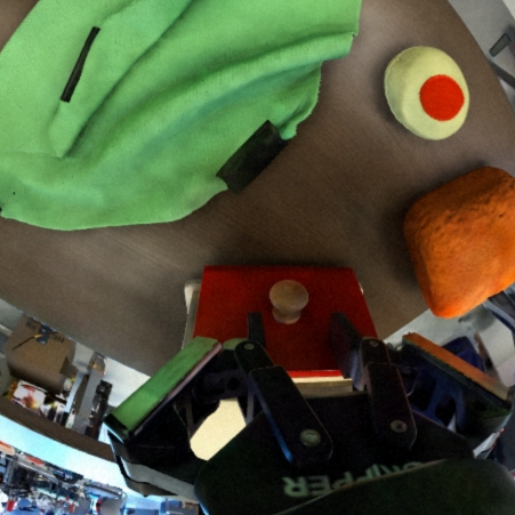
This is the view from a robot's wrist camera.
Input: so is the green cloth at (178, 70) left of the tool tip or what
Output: Yes
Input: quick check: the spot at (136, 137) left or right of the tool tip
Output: Pretty sure it's left.
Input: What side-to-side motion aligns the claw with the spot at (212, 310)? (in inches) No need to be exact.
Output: From here, 2 in to the left.
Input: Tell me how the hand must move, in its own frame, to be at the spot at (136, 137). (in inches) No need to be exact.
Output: It's 4 in to the left, 4 in up and 1 in forward.
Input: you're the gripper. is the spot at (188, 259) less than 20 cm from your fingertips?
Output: Yes
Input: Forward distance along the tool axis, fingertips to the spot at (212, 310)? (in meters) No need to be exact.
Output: 0.02 m in the pointing direction.
